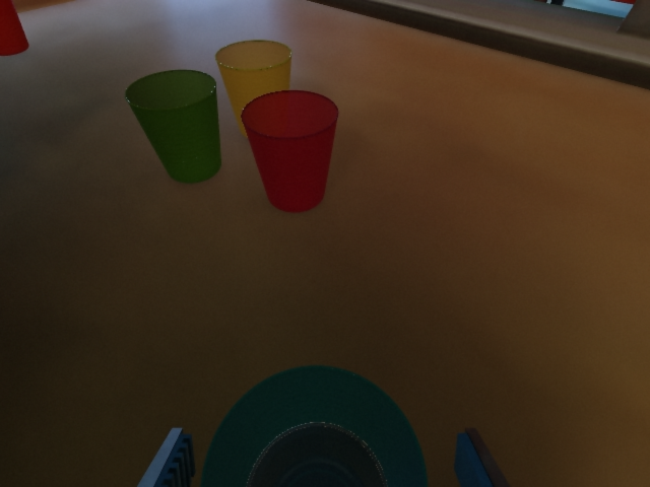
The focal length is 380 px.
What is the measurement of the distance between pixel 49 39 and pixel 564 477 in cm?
86.1

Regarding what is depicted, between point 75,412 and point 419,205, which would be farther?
point 419,205

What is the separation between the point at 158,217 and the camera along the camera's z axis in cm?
33.6

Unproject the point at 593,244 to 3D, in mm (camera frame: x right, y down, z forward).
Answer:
(219, 0, 313)

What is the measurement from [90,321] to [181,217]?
0.362ft

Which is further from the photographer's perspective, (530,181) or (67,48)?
(67,48)

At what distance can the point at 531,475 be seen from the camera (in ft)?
0.654

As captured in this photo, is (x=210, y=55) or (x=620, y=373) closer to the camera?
(x=620, y=373)

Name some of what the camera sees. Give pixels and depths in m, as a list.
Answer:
- green plastic cup (182, 124): 0.312 m
- red plastic cup (306, 133): 0.342 m

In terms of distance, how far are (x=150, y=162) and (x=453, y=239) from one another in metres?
0.305

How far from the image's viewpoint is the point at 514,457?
0.674 ft

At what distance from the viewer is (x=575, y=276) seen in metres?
0.290

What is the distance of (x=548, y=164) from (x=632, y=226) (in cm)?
9.7

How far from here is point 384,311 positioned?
26.8cm

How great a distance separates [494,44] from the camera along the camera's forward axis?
2.018 feet

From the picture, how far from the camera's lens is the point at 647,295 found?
0.277 meters

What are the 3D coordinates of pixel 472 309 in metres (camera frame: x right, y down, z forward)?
(0.104, 0.047, 0.269)

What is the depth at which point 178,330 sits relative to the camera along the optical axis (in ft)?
0.849
